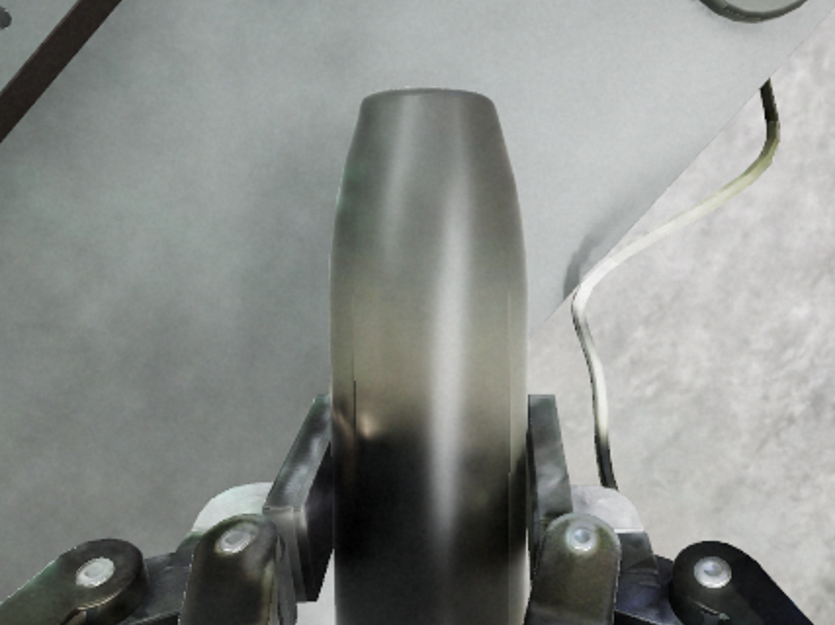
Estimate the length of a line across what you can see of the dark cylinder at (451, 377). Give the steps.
Real span ≈ 3.6 cm
Opposite edges: (330, 377), (527, 377)
Span in the image = 527 − 330 = 197 px
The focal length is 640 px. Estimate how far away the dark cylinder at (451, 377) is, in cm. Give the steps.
Distance from the camera = focal length × real span ÷ span in the image = 640 × 3.6 ÷ 197 = 11.7 cm
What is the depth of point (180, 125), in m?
0.203
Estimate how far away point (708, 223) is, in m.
1.109
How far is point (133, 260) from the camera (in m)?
0.207
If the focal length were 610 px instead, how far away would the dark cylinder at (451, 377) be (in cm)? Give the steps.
Distance from the camera = focal length × real span ÷ span in the image = 610 × 3.6 ÷ 197 = 11.1 cm
